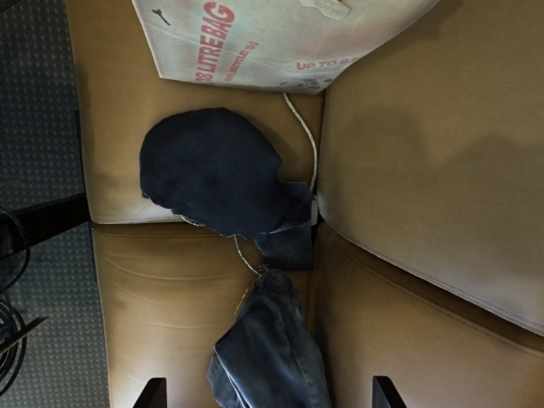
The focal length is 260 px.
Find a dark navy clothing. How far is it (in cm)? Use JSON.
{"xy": [222, 153], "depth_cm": 46.2}
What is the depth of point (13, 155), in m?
0.910
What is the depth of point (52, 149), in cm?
92.1
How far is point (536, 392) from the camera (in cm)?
25.1
